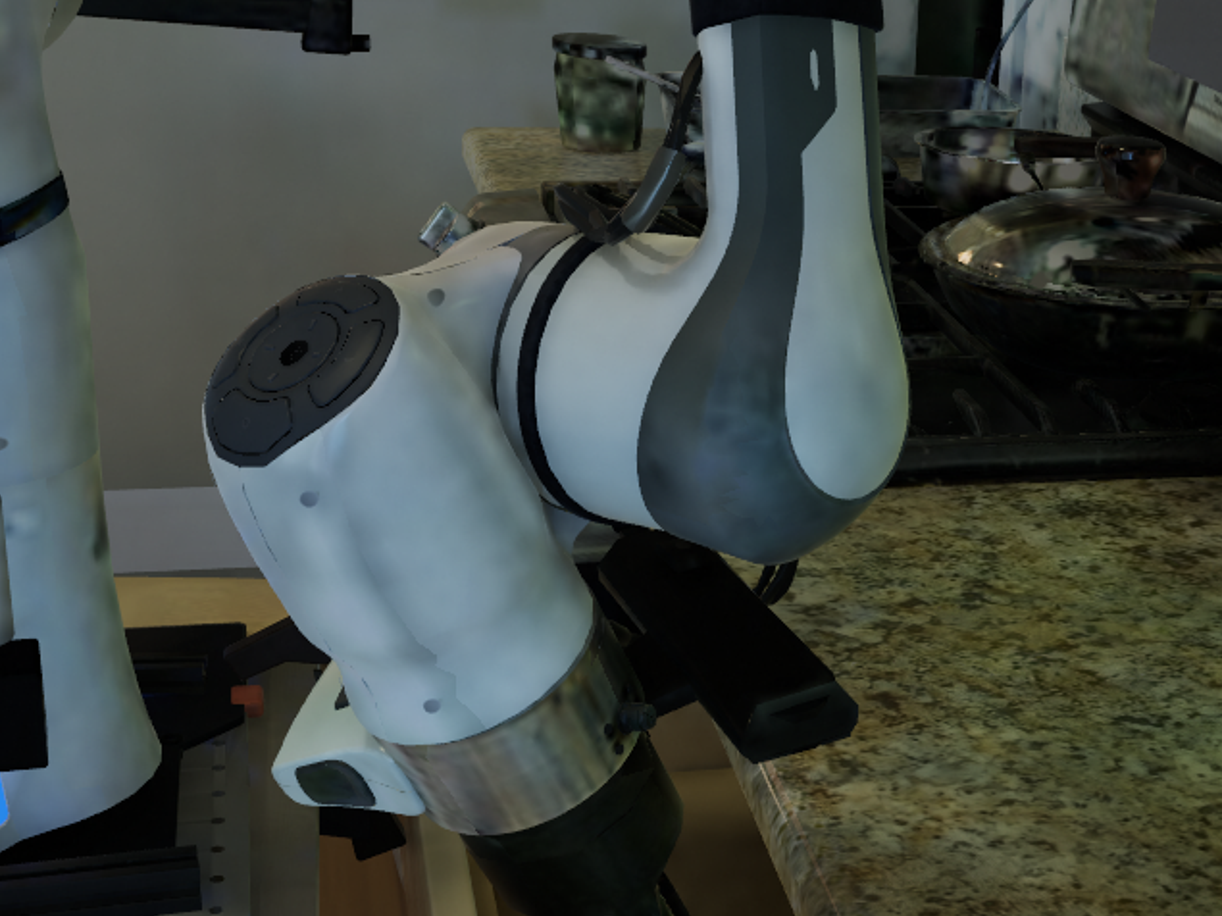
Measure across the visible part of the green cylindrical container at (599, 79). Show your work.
True size ≈ 11.5 cm
Opposite edges: (599, 34), (599, 153)
Size in pixels = 153 − 34 = 119 px
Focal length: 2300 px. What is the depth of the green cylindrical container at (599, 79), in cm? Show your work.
Depth = focal length × true size / size in pixels = 2300 × 11.5 / 119 = 222.3 cm
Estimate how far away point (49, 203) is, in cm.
84.9
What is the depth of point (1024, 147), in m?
1.657
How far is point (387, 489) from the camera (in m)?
0.682
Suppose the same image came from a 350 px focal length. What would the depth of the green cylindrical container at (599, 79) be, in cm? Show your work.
Depth = focal length × true size / size in pixels = 350 × 11.5 / 119 = 33.8 cm
